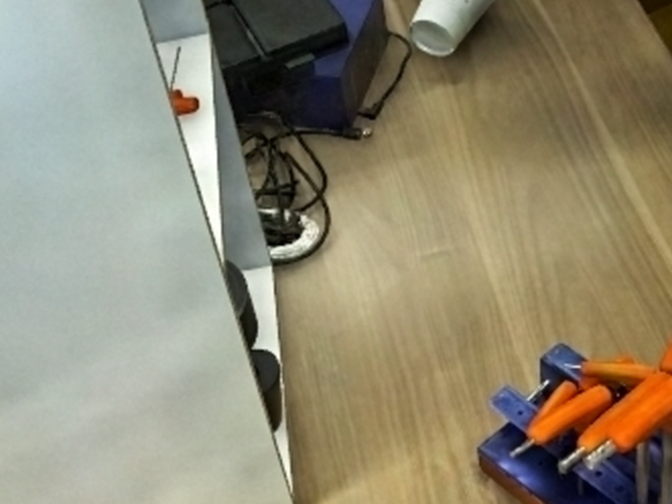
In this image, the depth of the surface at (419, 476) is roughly 115.6 cm.
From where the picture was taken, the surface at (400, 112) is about 150.8 cm away.
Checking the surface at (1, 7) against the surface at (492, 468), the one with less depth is the surface at (1, 7).
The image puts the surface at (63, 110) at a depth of 80.1 cm.
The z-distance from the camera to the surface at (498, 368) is 122.8 cm.
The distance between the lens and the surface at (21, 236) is 87.2 cm.
